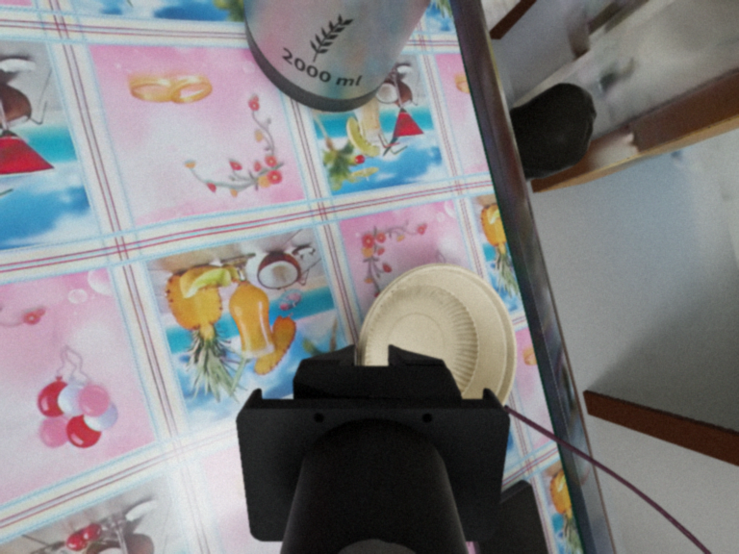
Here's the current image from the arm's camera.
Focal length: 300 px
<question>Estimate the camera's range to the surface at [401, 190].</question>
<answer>~29.3 centimetres</answer>
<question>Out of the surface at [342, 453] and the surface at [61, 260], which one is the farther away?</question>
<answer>the surface at [61, 260]</answer>
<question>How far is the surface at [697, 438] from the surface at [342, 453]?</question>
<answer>~157.5 centimetres</answer>
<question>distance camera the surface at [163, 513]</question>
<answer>~21.0 centimetres</answer>
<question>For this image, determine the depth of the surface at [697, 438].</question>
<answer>~105.6 centimetres</answer>
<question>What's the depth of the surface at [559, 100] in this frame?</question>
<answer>~100.1 centimetres</answer>
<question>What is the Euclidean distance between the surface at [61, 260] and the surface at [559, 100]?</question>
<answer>~128.5 centimetres</answer>
